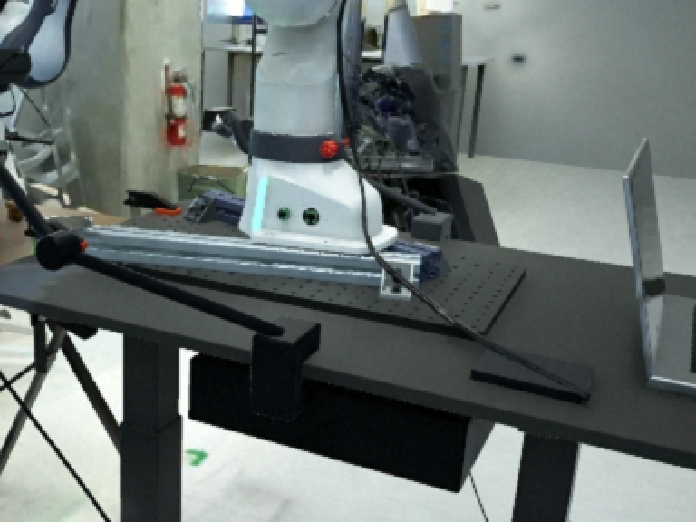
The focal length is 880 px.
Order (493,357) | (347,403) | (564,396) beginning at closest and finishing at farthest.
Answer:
1. (564,396)
2. (493,357)
3. (347,403)

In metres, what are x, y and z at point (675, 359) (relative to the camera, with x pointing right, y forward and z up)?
(0.348, 0.991, -0.106)

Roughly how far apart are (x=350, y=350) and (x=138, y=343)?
1.616ft

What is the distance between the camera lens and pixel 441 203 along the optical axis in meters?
2.838

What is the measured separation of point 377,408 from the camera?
1.033 m

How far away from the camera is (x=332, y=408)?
1055 millimetres

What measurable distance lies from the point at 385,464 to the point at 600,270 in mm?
505

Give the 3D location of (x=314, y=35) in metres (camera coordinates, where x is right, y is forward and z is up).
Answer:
(-0.046, 1.183, 0.302)

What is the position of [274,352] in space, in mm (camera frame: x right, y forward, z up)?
(-76, 908, -95)

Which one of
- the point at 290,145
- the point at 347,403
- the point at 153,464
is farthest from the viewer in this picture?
the point at 153,464

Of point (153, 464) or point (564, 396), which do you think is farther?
point (153, 464)

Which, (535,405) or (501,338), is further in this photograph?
(501,338)

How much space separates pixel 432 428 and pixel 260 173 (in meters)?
0.410

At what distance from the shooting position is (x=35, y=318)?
1284 millimetres

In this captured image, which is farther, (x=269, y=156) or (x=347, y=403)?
(x=269, y=156)

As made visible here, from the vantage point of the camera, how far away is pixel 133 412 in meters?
1.383

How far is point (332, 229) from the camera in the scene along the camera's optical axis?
1167 mm

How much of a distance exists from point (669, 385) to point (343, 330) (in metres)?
0.348

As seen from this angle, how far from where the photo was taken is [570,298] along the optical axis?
1.220 m

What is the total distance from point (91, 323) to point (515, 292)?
1.866 feet

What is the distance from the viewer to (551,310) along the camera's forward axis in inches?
45.80

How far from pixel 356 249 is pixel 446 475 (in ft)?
1.003

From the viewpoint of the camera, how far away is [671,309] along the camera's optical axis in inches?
45.63
